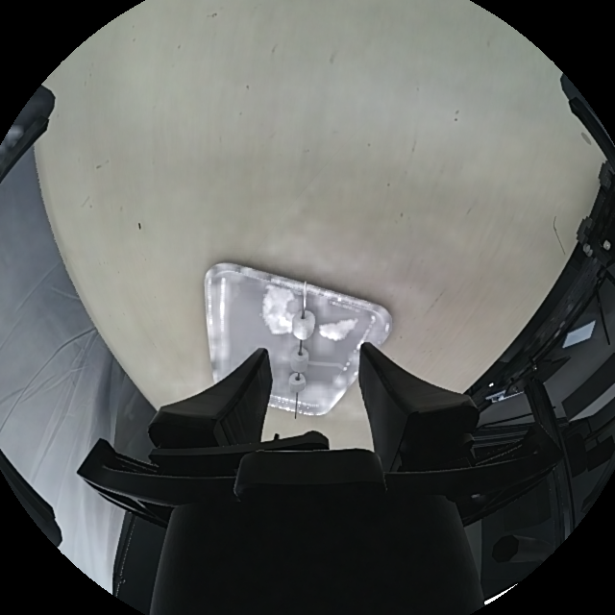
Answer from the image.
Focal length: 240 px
[request] How far away does the surface at column 184, row 233 sit from the point where this was shot? No need to be exact.
[reply] approximately 8 in
[request] Say how far the surface at column 239, row 123 is from the surface at column 471, row 278. No need to be exact.
[reply] approximately 9 in
[request] Which of these two is further from the camera: the surface at column 428, row 213, the surface at column 239, row 123?
[reply] the surface at column 428, row 213
[request] How far does the surface at column 332, row 136 lie from the point of view of this shot? No need to be exact.
[reply] approximately 5 in
